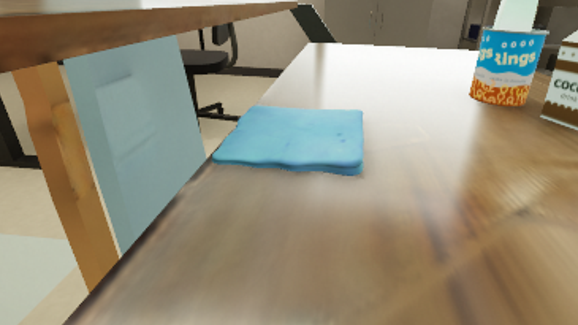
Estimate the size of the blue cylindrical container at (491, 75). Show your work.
Real span: about 8.1 cm
Opposite edges: (499, 105), (515, 31)
Span in the image = sqrt((515 - 499)^2 + (105 - 31)^2) = 76 px
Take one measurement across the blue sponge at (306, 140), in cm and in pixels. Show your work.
Real span: about 10.7 cm
Opposite edges: (226, 136), (364, 143)
Span in the image = sqrt((364 - 226)^2 + (143 - 136)^2) = 138 px
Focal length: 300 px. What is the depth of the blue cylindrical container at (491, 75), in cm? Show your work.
Distance = focal length * real span / span in the image = 300 * 8.1 / 76 = 32.0 cm
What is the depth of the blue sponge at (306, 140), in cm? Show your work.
Distance = focal length * real span / span in the image = 300 * 10.7 / 138 = 23.3 cm
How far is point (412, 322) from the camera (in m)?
0.111
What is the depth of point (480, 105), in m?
0.351
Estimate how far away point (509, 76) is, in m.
0.336
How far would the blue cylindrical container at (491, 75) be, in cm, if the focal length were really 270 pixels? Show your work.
Distance = focal length * real span / span in the image = 270 * 8.1 / 76 = 28.8 cm
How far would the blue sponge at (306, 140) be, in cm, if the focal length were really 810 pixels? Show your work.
Distance = focal length * real span / span in the image = 810 * 10.7 / 138 = 62.8 cm
